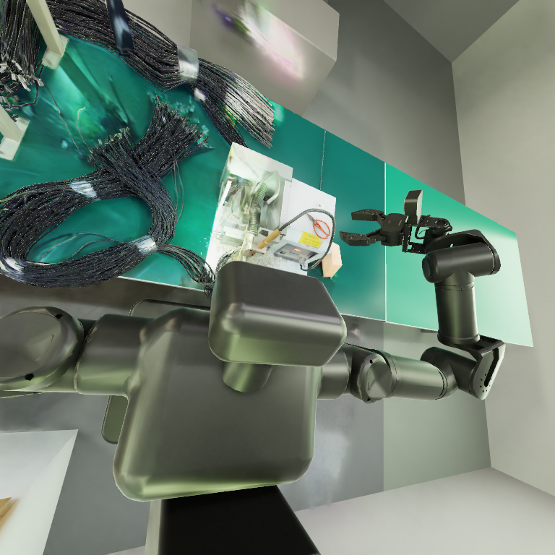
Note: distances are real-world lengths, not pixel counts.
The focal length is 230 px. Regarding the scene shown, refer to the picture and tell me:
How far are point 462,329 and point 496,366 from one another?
0.325 feet

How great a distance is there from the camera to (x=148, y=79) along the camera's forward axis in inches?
31.74

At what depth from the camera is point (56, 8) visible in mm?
686

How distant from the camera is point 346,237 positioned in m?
0.673

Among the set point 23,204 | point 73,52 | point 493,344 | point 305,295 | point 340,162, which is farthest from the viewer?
point 340,162

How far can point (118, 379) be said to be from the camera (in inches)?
10.35

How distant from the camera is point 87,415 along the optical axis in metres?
1.161

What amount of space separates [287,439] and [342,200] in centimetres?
104.8

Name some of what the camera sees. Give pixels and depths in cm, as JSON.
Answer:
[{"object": "soldering iron station", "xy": [261, 245], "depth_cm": 60.9}]

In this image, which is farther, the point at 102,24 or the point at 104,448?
the point at 104,448

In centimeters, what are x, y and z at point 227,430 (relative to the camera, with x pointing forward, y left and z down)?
(27.1, 5.9, 18.4)

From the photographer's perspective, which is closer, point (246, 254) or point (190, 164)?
point (246, 254)

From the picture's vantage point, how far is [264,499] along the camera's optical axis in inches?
11.01

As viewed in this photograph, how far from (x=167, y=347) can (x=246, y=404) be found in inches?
4.81

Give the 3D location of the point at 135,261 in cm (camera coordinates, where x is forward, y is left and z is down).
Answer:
(65.7, 41.4, -4.5)

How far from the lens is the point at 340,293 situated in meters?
0.998

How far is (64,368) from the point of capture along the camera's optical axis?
9.45 inches

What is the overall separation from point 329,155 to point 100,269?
1075mm
